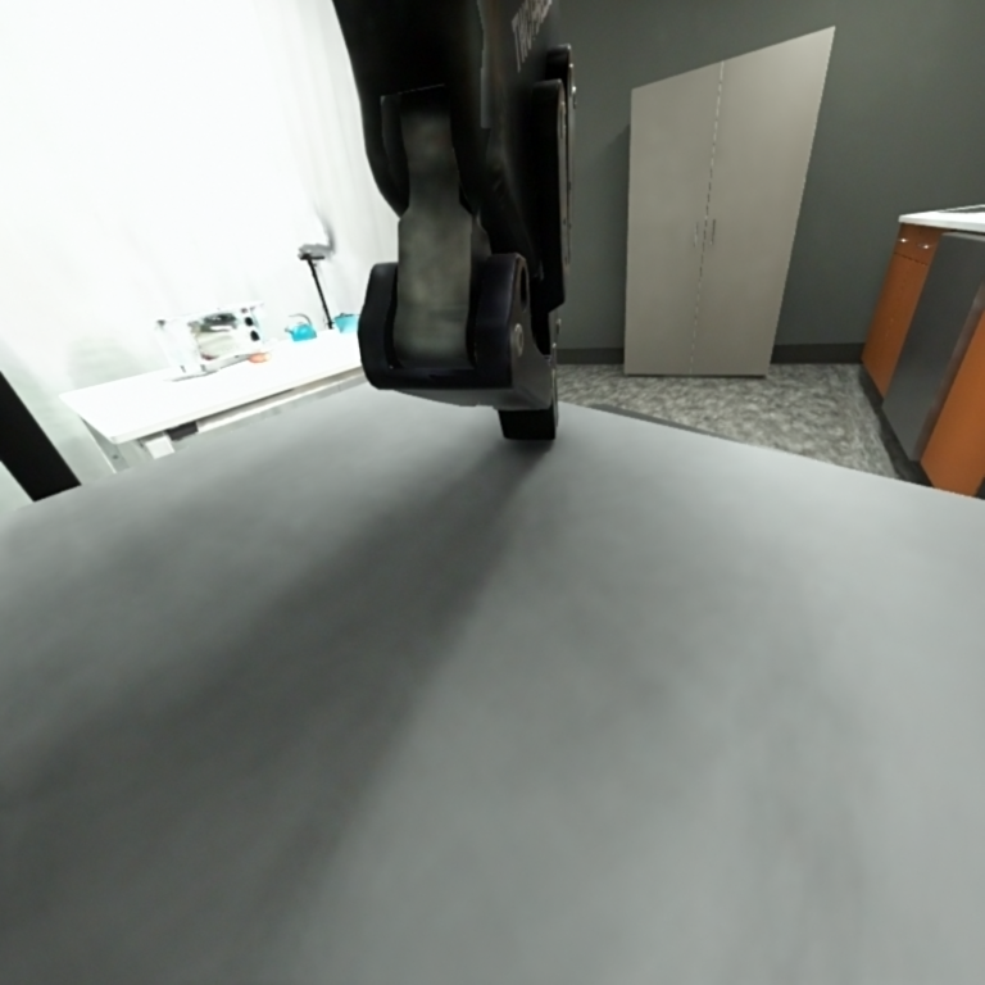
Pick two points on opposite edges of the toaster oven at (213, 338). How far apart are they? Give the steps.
Real size ≈ 45.3 cm
Edges: (162, 348), (261, 329)
Size in the image = sqrt((261 - 162)^2 + (348 - 329)^2) = 101 px
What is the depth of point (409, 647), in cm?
9.3
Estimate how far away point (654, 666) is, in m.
0.080
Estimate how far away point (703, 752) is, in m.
0.066
